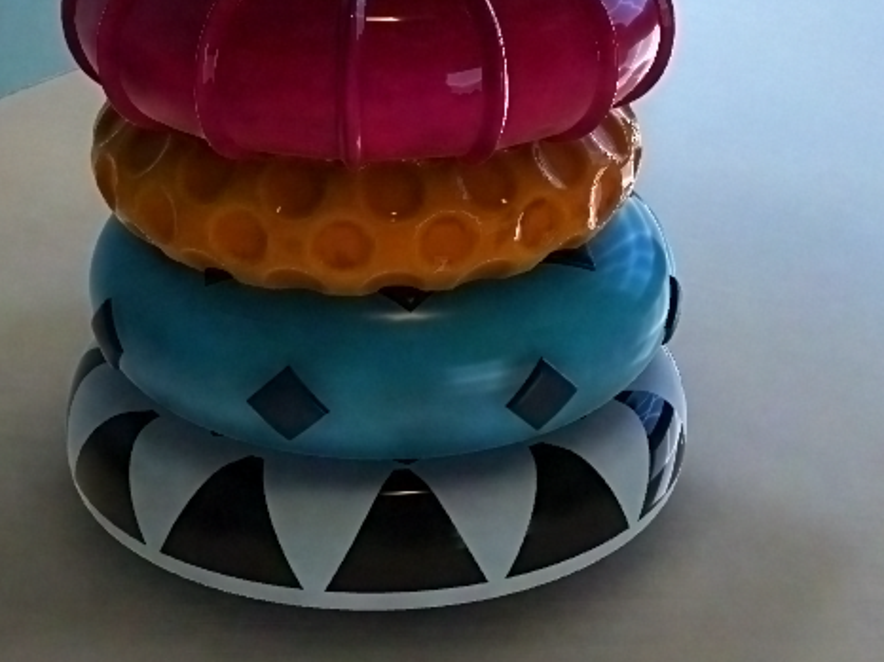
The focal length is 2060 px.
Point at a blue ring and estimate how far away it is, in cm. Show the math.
Pixel: (543, 380)
Endpoints: (98, 346), (678, 318)
Size in pixels = sqrt((678 - 98)^2 + (346 - 318)^2) = 581 px
Real size: about 9.1 cm
Depth = focal length * real size / size in pixels = 2060 * 9.1 / 581 = 32.3 cm
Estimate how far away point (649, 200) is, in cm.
48.3
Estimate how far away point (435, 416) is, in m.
0.302
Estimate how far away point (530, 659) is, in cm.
31.0
